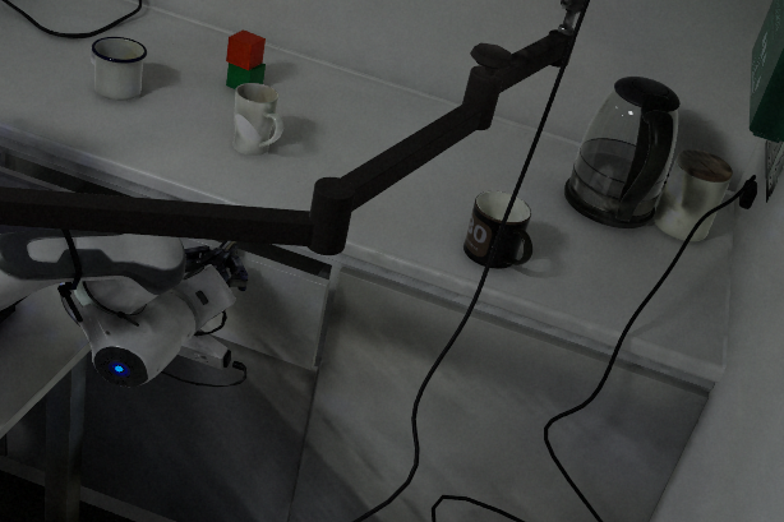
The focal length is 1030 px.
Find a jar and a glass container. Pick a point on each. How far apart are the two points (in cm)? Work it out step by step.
Jar: pixel (682, 208), depth: about 178.9 cm
Glass container: pixel (616, 169), depth: about 175.3 cm
Gap in the image plane: about 13.8 cm
Depth gap = 178.9 - 175.3 = 3.6 cm
Distance = sqrt(gap in the image plane^2 + depth gap^2) = sqrt(13.8^2 + 3.6^2) = 14.3 cm
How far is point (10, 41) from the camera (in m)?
1.90
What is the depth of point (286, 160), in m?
1.76
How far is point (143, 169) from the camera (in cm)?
164.3
